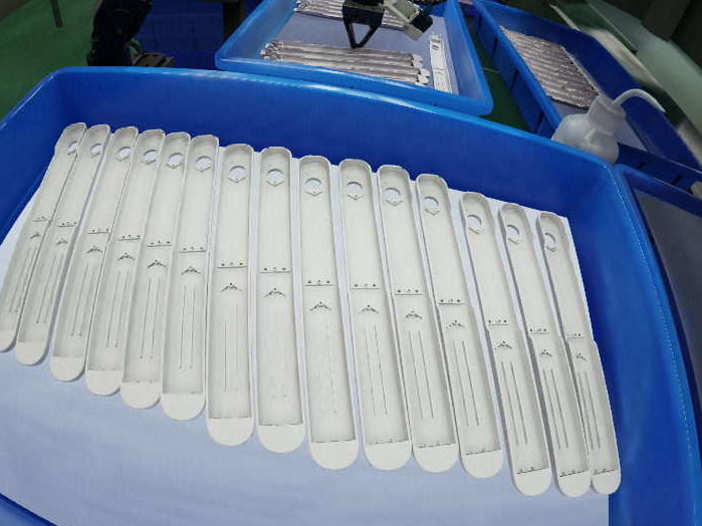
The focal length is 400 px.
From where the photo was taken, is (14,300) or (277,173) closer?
(14,300)

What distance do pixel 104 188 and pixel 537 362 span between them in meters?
0.37

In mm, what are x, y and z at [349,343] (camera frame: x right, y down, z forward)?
(-1, 53, 257)

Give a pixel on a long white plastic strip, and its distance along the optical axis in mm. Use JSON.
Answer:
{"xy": [313, 265], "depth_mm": 285}

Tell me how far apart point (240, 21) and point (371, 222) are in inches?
31.06

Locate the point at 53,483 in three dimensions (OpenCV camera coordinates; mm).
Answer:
(-184, 135, 172)

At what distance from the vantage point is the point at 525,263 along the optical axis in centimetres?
31.1

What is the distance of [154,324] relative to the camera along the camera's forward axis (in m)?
0.24

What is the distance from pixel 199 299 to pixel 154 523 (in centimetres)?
14.8

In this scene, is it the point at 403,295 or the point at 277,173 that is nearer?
the point at 403,295

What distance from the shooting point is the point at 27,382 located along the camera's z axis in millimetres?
203

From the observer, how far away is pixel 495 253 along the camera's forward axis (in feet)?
1.02

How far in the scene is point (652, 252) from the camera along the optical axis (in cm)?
26.3

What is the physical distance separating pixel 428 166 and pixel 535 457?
252 mm

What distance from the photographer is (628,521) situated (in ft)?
0.61

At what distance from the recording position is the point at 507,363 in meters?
0.26

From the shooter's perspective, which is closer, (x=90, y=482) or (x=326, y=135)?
(x=90, y=482)

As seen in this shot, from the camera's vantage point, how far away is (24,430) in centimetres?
18.5
